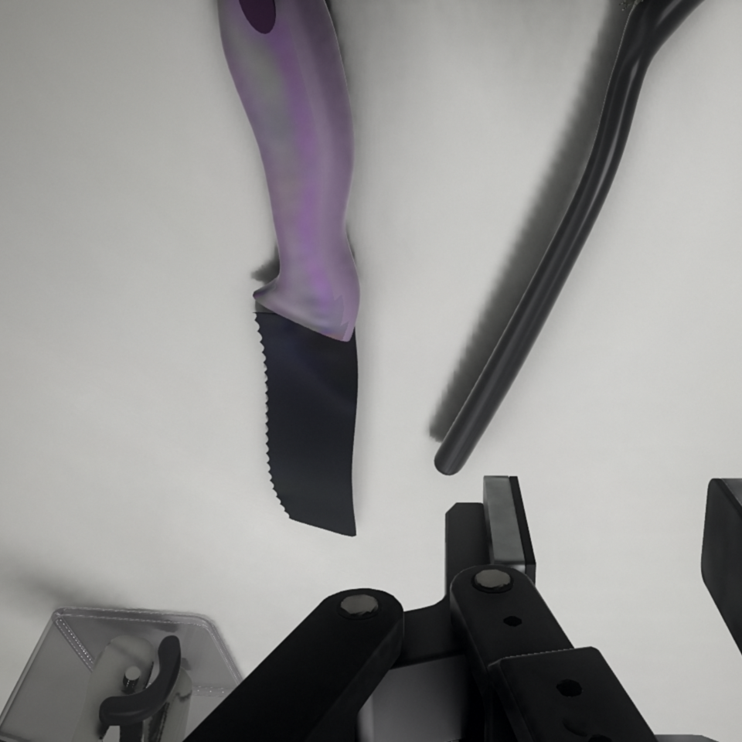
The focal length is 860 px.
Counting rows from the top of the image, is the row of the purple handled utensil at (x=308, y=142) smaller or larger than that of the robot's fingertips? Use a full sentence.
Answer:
The row number is smaller for the purple handled utensil at (x=308, y=142).
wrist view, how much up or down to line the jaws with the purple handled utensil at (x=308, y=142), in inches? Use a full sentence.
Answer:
The gripper's vertical error to the purple handled utensil at (x=308, y=142), expressed in its own frame, is 2.8 inches up.
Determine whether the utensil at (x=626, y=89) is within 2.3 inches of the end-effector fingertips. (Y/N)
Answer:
N
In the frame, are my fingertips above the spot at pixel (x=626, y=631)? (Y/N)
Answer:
Y.
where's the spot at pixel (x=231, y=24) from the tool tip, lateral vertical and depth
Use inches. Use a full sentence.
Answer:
The move that takes the tool tip to the spot at pixel (x=231, y=24), in its own frame, is 3.3 inches to the left, 3.9 inches up and 3.0 inches forward.
